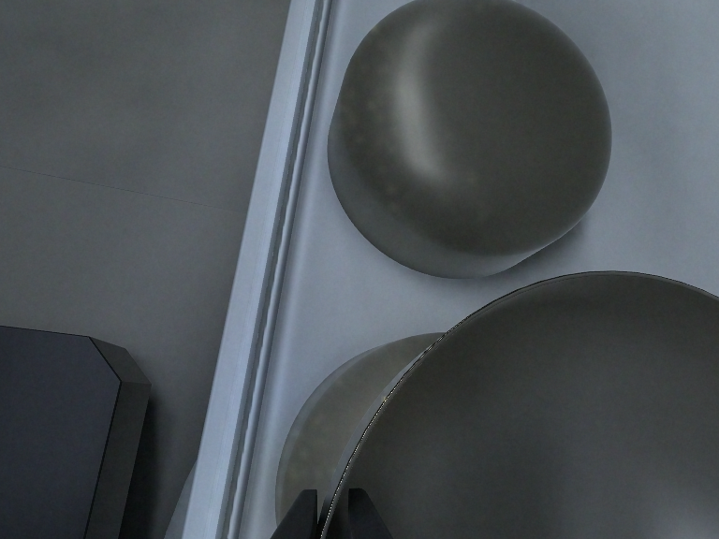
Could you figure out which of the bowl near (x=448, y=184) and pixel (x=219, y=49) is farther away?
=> pixel (x=219, y=49)
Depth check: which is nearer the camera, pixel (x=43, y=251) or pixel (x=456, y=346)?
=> pixel (x=456, y=346)
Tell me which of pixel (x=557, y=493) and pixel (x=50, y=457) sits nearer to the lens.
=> pixel (x=557, y=493)
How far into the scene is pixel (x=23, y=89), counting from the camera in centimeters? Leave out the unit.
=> 111.8
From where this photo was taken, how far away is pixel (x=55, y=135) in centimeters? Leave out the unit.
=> 110.5
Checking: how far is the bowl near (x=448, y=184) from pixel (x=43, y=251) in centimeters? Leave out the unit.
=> 108.8
